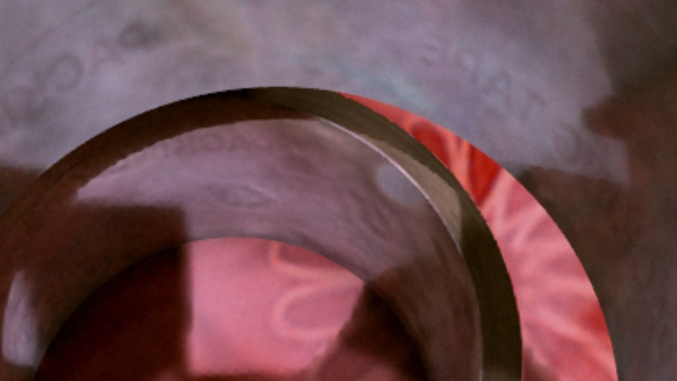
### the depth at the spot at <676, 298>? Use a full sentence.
The picture puts the spot at <676, 298> at a depth of 3.2 in.

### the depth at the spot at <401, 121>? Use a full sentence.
The picture puts the spot at <401, 121> at a depth of 7.6 in.

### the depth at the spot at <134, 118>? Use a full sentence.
The picture puts the spot at <134, 118> at a depth of 5.4 in.

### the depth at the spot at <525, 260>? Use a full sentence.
The picture puts the spot at <525, 260> at a depth of 6.9 in.

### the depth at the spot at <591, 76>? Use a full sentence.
The picture puts the spot at <591, 76> at a depth of 3.4 in.

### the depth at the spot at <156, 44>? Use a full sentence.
The picture puts the spot at <156, 44> at a depth of 4.1 in.

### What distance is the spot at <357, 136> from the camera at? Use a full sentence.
In this image, the depth of the spot at <357, 136> is roughly 5.2 in.

